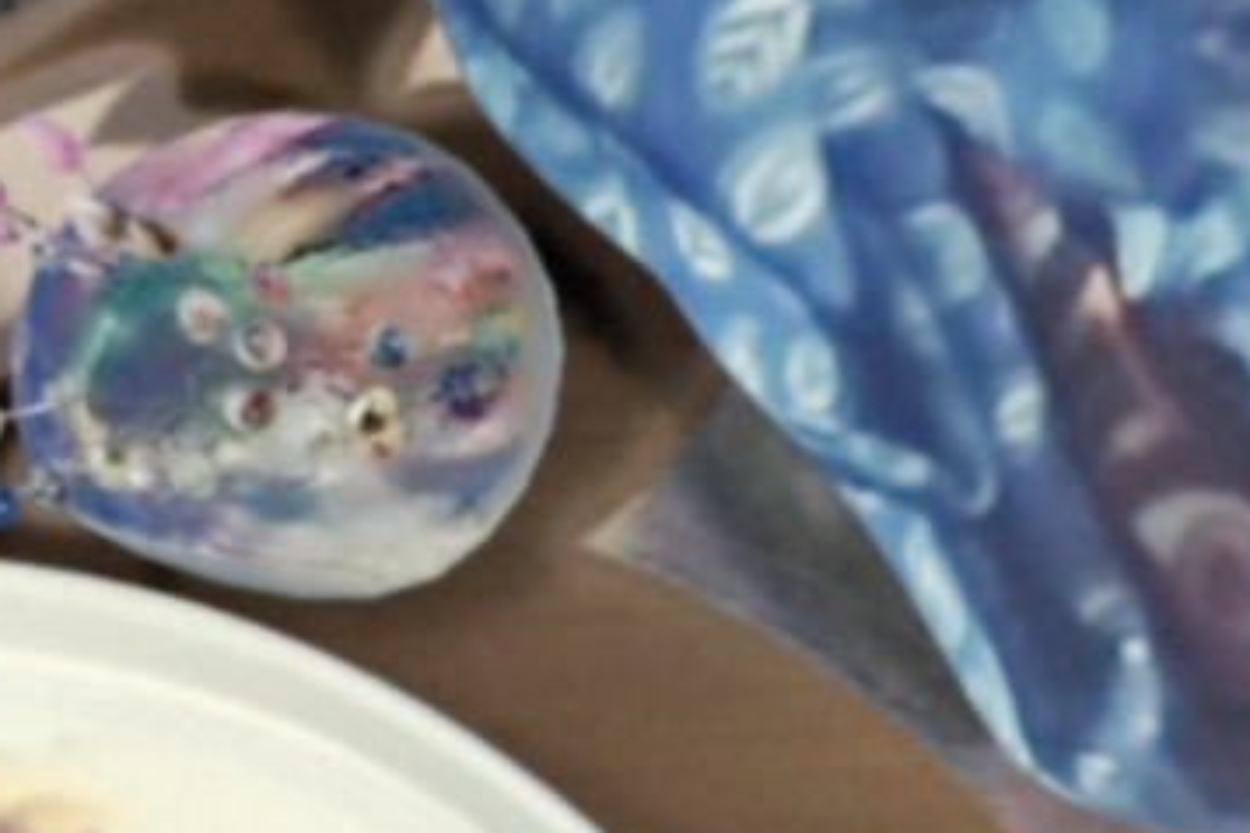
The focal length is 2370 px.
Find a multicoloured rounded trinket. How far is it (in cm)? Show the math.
Location: (323, 302)
Opposite edges: (14, 353), (563, 353)
Size in the image = 563 - 14 = 549 px
Actual size ≈ 7.1 cm
Distance = focal length · actual size / size in the image = 2370 · 7.1 / 549 = 30.7 cm
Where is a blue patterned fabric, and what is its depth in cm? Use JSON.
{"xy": [1020, 208], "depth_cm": 28.2}
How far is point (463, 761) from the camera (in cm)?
28.4
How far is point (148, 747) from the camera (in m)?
0.302
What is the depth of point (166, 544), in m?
0.307
